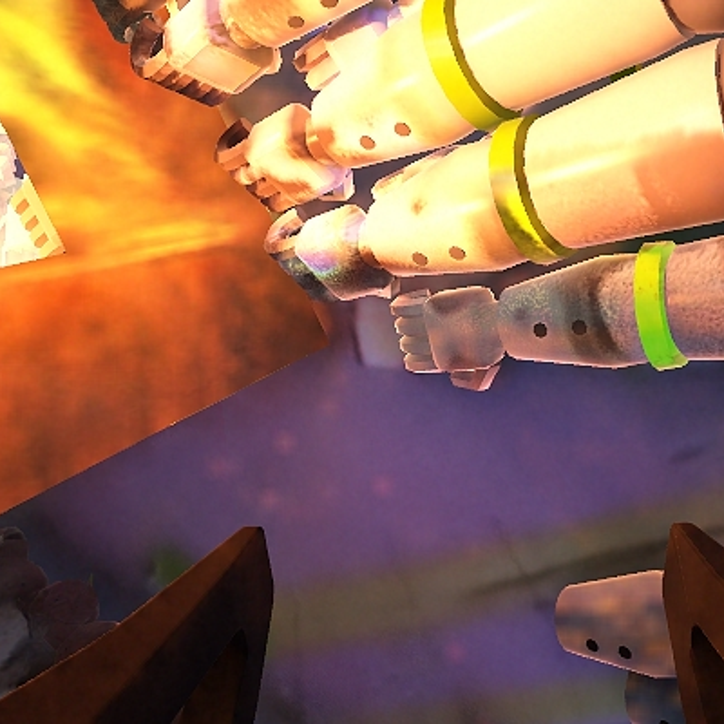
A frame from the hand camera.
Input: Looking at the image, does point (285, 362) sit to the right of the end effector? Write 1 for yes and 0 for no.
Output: 0
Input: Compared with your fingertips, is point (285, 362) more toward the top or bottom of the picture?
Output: Top.
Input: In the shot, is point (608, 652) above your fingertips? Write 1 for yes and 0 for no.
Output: 0.
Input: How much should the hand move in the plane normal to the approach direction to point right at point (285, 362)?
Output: 0.059 m left, 0.039 m down.
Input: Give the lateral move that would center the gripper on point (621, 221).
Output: 0.032 m right.
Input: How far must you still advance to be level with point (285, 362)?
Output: 0.130 m.
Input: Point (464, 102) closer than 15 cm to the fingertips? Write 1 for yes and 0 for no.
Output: 1
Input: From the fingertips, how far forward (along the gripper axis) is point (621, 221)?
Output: 0.062 m.
